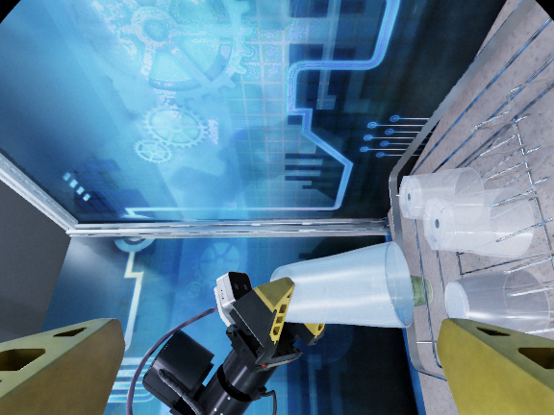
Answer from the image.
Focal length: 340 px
The surface at (x=531, y=25) lies at roughly 40 centimetres from the camera.
The distance separating the silver wire dish rack seen at (x=545, y=91) and the surface at (x=141, y=120) is roughly 63 centimetres.
The straight-line distance between the blue clear cup seen at (x=387, y=298) and the surface at (x=194, y=97) is 48 centimetres.
